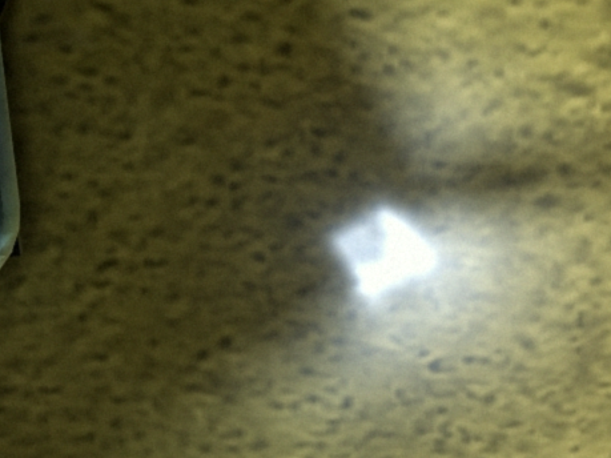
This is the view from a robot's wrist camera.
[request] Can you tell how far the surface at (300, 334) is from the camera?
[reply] Approx. 22.3 centimetres.
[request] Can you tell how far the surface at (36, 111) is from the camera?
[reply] Approx. 20.2 centimetres.
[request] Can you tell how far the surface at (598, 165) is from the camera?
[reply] Approx. 21.2 centimetres.
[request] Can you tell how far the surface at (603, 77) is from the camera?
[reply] Approx. 20.6 centimetres.
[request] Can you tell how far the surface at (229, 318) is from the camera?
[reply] Approx. 22.0 centimetres.
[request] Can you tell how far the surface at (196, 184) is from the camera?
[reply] Approx. 20.9 centimetres.
